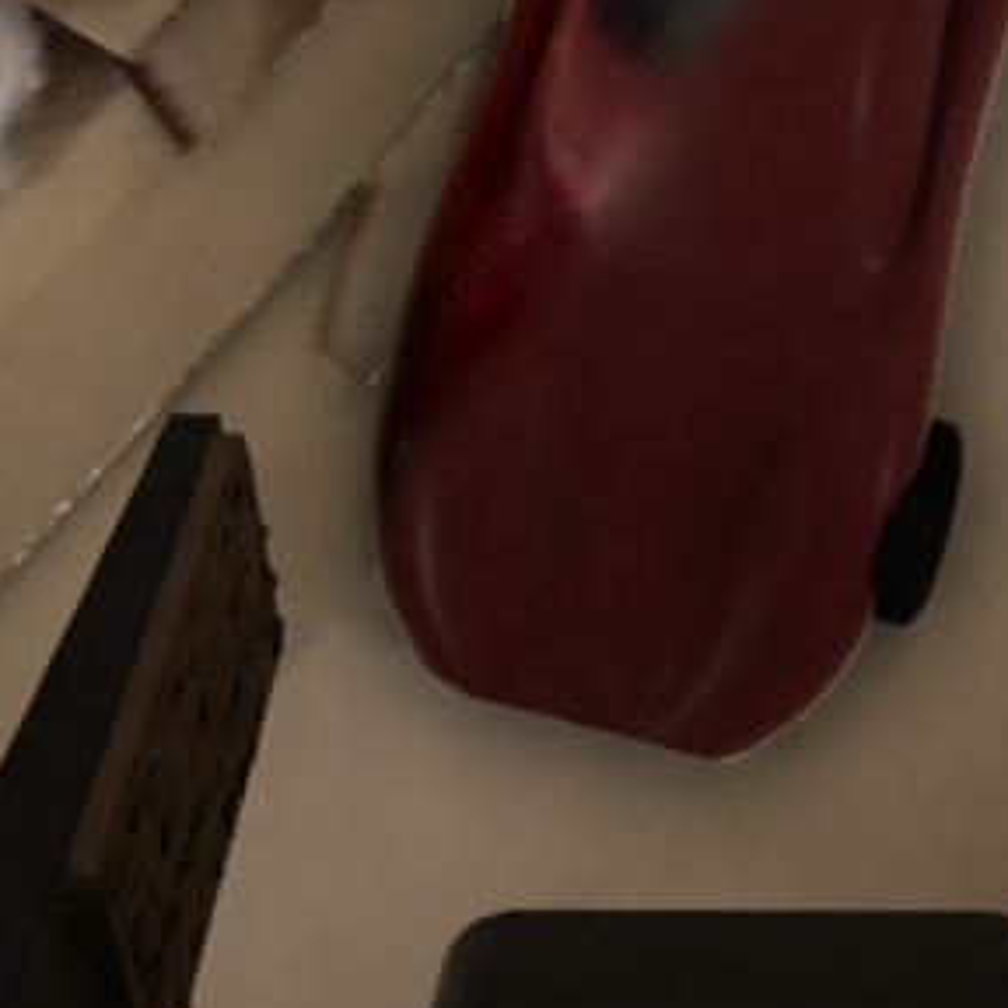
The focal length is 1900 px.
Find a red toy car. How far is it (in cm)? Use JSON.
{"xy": [810, 29], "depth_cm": 21.9}
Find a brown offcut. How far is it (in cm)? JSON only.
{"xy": [232, 54], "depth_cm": 26.2}
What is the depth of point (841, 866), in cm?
25.8
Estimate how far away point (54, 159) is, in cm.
26.3
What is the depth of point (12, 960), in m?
0.112
